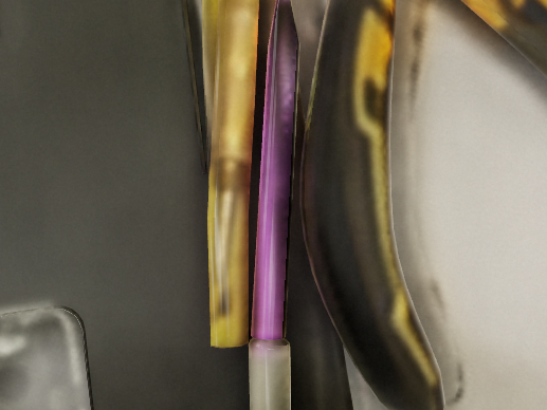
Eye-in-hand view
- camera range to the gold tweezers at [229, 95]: 84 mm
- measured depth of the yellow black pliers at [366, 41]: 84 mm
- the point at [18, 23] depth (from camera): 90 mm
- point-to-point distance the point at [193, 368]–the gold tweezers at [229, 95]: 53 mm
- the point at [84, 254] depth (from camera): 86 mm
